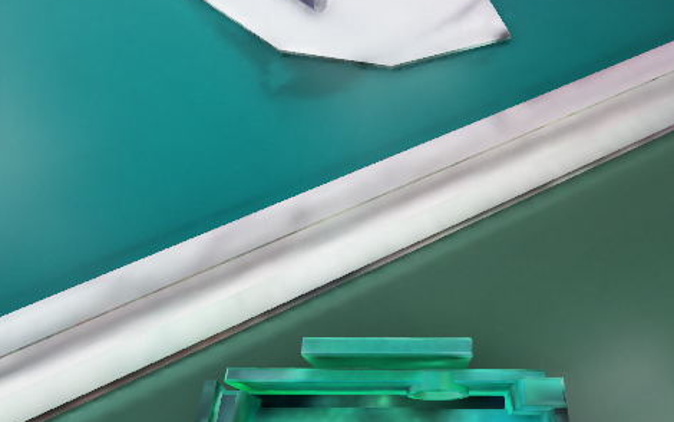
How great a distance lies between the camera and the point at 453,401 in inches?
3.49

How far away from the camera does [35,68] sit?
0.227 m

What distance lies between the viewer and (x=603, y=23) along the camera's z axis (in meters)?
0.183

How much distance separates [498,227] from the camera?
0.142 metres

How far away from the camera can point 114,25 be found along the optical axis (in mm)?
237

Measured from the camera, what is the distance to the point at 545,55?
0.178m

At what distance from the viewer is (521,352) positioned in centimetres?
11.7

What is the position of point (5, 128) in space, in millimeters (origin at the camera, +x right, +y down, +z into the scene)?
(-124, -29, 207)

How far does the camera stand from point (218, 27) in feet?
0.734

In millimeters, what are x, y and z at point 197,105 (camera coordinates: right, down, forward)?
(-49, -40, 196)

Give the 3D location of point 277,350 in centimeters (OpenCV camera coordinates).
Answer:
(-1.4, 4.6, 13.5)

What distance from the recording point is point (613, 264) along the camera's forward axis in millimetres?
125
